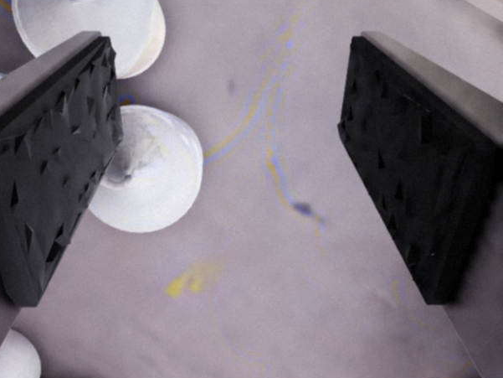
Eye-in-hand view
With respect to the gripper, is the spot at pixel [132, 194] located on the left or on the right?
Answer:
left
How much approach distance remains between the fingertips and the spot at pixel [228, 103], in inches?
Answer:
about 2.4 in
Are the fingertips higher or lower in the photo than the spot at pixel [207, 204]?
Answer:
higher
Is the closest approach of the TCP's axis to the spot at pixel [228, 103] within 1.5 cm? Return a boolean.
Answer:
false
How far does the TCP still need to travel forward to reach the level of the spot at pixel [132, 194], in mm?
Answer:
about 16 mm
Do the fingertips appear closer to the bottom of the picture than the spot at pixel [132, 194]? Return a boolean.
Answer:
false
